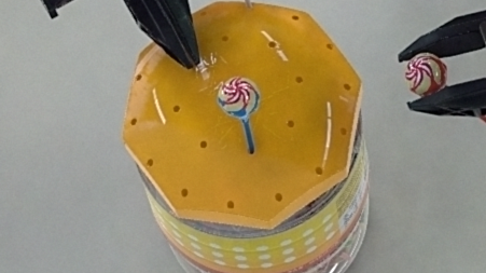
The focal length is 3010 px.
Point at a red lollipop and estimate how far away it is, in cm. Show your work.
Location: (428, 69)
Edges: (405, 81), (446, 64)
Size in the image = sqrt((446 - 405)^2 + (81 - 64)^2) = 44 px
Actual size ≈ 2.6 cm
Distance = focal length * actual size / size in the image = 3010 * 2.6 / 44 = 177.9 cm
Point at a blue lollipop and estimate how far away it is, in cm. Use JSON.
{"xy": [241, 105], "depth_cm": 177.6}
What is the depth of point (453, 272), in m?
2.04
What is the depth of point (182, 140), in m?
1.85
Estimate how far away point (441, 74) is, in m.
1.80
